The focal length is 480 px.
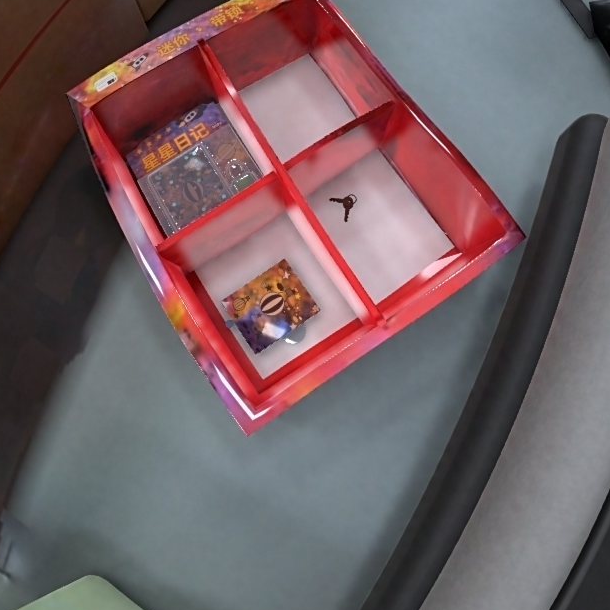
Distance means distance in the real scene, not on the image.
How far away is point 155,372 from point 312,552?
0.206 metres

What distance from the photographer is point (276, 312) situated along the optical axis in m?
0.392

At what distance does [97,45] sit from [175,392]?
0.327 metres

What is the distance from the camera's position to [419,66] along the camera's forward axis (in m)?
0.424

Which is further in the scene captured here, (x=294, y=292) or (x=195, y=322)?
(x=294, y=292)

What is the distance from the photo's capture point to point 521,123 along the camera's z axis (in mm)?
416

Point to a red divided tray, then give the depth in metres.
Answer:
[406,265], 0.400 metres

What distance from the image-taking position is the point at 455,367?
1.297ft

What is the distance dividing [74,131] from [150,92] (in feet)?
0.414

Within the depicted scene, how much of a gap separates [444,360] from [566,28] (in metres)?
0.410

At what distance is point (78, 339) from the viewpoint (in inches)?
15.90

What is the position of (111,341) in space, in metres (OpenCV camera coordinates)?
(-0.172, 0.037, 0.403)

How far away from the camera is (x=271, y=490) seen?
15.29 inches

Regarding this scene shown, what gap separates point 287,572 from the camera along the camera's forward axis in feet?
1.248

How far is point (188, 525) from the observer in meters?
0.386

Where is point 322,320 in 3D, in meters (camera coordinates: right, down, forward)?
(0.014, 0.013, 0.397)

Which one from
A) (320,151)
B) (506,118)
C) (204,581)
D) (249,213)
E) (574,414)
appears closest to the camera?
(574,414)

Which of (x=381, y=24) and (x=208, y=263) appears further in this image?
(x=381, y=24)

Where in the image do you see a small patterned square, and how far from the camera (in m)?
(258, 314), 0.392 m
